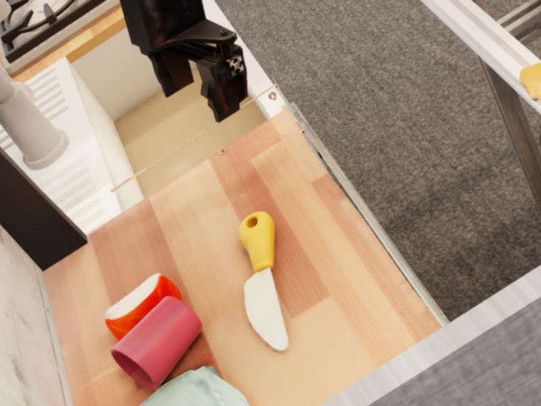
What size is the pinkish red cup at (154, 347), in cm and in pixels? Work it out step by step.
Actual size ≈ 6.5 cm
Edge pixels: (128, 374), (192, 310)
Apparent size = √((192 − 128)² + (374 − 310)²) = 91 px
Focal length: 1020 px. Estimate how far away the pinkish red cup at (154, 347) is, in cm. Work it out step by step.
Distance from the camera = focal length × actual size / apparent size = 1020 × 6.5 / 91 = 72.9 cm
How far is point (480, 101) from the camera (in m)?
1.55
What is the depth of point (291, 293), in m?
0.70
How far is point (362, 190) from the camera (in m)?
1.54
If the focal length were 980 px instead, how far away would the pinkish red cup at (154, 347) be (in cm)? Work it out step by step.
Distance from the camera = focal length × actual size / apparent size = 980 × 6.5 / 91 = 70.0 cm
